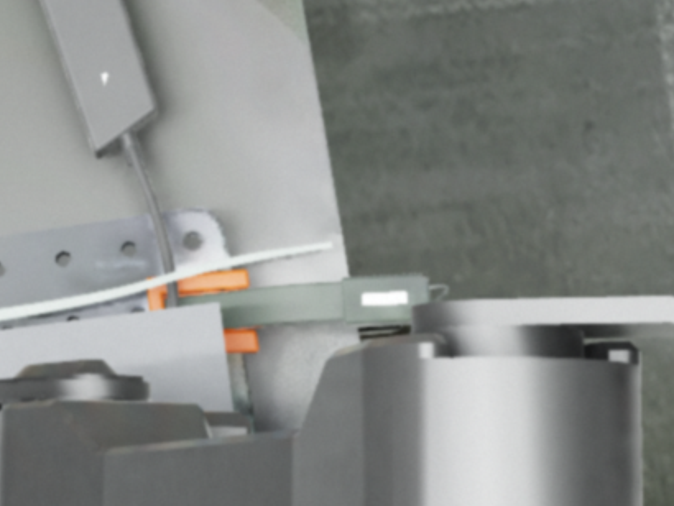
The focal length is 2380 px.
### Estimate depth: the hub at (84,15). [feet] Roughly is fine.
3

### What's the depth to pixel (130,170), in feet? Roughly is fine.
3

### Which has more distance from the camera: pixel (543,255) or pixel (176,498)?
pixel (543,255)

### distance from camera to pixel (538,293), in feet? Roughly is fine.
6

### Based on this photo, what's the distance between the hub at (84,15) and pixel (651,406), in feet? Roughly is fine.
3

### Can you measure pixel (130,170) to pixel (109,450), in feet? Roughly is fine.
1

